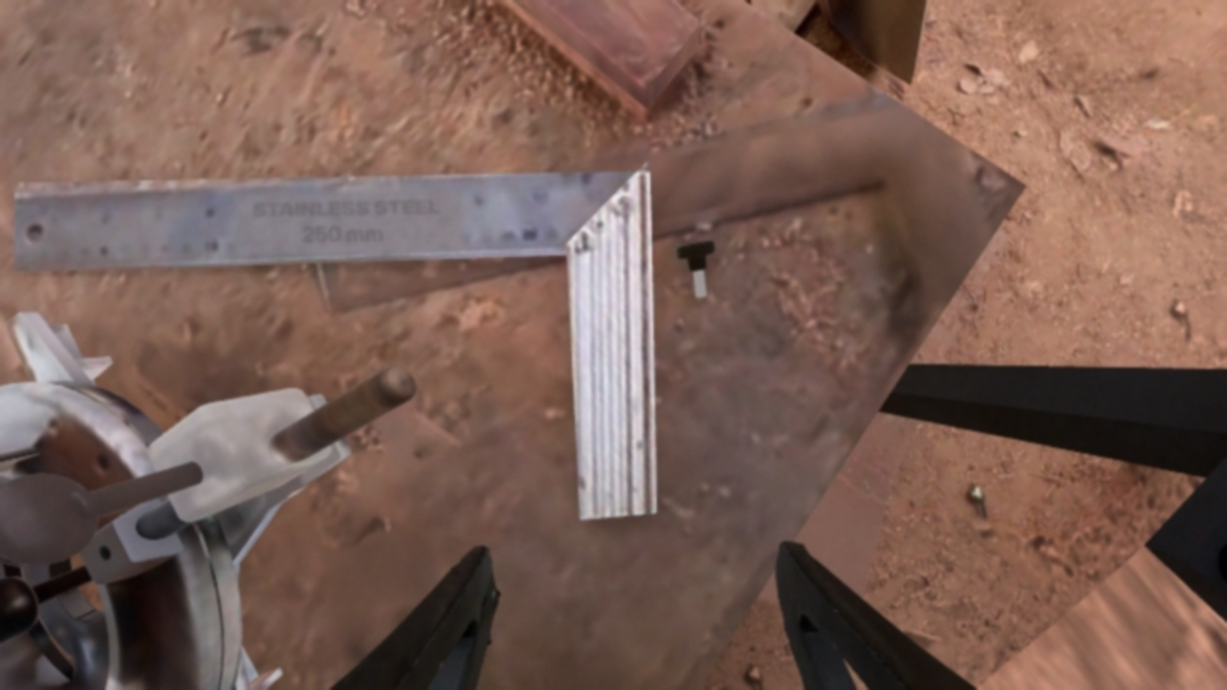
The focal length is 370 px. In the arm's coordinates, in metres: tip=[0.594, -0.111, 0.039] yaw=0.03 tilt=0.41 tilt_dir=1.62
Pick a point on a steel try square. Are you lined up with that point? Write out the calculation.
Steel try square: pixel (56, 238)
Spot straight below the gripper: (628, 482)
Gap right in the picture: about -0.261 m
Gap up in the picture: about 0.109 m
Picture right, in the arm's axes = (cos(yaw), sin(yaw)) = (cos(0.03), sin(0.03)) = (1.000, 0.030)
Picture up, in the arm's axes = (-sin(yaw), cos(yaw)) = (-0.030, 1.000)
Move = gap right * picture right + gap up * picture up = -0.261 * (1.000, 0.030) + 0.109 * (-0.030, 1.000) = (-0.264, 0.101) m
Target = tip + move = (0.594, -0.111) + (-0.264, 0.101) = (0.330, -0.010) m
Distance to move = sqrt((-0.264)^2 + 0.101^2) = 0.283 m
Lined up (within 0.02 m)? 0.283 >= 0.02, so no
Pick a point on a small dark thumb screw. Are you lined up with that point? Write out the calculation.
Small dark thumb screw: pixel (705, 248)
Spot straight below the gripper: (628, 482)
Gap right in the picture: about 0.033 m
Gap up in the picture: about 0.096 m
Picture right, in the arm's axes = (cos(yaw), sin(yaw)) = (cos(0.03), sin(0.03)) = (1.000, 0.030)
Picture up, in the arm's axes = (-sin(yaw), cos(yaw)) = (-0.030, 1.000)
Move = gap right * picture right + gap up * picture up = 0.033 * (1.000, 0.030) + 0.096 * (-0.030, 1.000) = (0.030, 0.097) m
Target = tip + move = (0.594, -0.111) + (0.030, 0.097) = (0.624, -0.014) m
Distance to move = sqrt(0.030^2 + 0.097^2) = 0.102 m
Lined up (within 0.02 m)? 0.102 >= 0.02, so no
